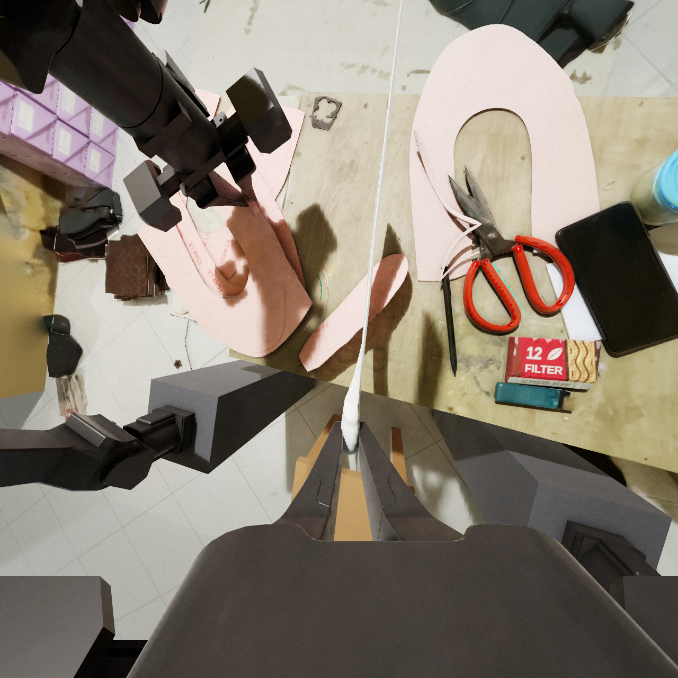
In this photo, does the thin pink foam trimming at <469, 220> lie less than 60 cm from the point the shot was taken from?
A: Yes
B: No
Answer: A
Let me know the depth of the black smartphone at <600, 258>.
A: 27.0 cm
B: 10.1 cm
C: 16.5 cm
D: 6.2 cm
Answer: A
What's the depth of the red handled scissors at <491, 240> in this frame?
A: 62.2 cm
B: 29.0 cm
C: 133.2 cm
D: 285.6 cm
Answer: B
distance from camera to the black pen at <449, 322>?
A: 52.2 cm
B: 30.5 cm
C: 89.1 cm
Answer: B
